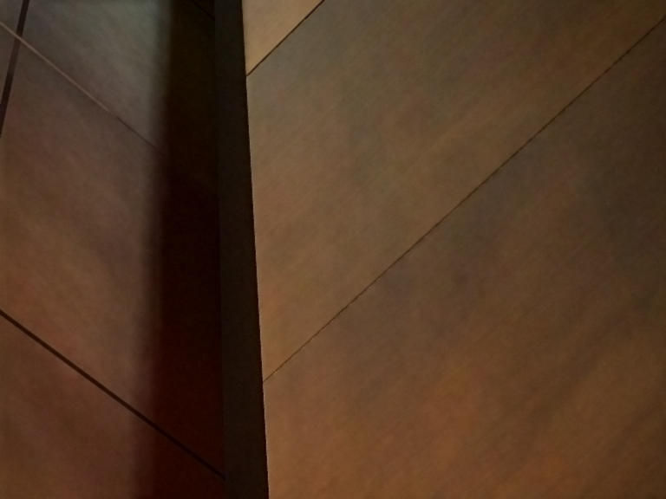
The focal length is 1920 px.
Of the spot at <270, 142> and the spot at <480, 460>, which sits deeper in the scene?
spot at <270, 142>
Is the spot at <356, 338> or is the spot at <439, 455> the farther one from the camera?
spot at <356, 338>
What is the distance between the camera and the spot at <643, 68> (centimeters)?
90.7
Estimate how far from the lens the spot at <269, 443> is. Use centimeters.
95.9
